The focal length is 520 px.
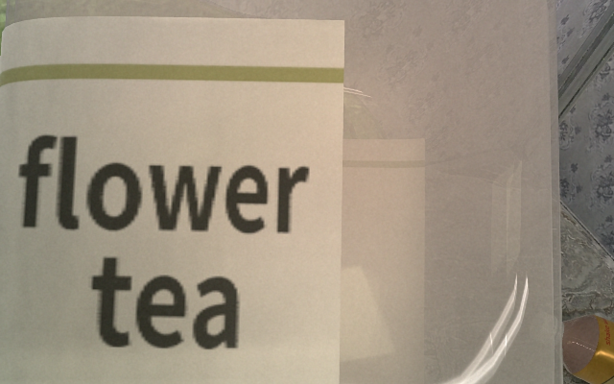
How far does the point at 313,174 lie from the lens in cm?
4.4

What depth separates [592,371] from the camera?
1.682ft

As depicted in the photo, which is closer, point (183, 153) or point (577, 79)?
point (183, 153)

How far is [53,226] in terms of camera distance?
0.044 m

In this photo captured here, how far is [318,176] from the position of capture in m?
0.044

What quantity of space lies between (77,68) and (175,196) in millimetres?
14

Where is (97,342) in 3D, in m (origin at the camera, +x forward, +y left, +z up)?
(0.043, 0.017, -0.013)

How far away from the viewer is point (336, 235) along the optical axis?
0.144 ft

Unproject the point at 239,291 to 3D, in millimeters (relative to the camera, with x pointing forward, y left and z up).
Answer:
(43, 6, -8)

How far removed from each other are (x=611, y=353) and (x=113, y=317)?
576 millimetres

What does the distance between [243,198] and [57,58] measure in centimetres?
2.1

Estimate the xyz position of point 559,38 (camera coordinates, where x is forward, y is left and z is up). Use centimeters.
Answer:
(66.7, -32.5, 19.7)

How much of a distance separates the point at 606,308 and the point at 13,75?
0.708 meters

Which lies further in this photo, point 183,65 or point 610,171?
point 610,171

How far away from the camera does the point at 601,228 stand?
2.501 feet

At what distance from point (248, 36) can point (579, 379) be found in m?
0.619

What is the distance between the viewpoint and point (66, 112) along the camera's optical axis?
4.5 centimetres

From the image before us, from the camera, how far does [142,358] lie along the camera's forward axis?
0.142 ft

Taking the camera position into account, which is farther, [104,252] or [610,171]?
[610,171]

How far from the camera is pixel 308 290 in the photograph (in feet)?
0.143

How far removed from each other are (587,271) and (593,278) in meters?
0.011
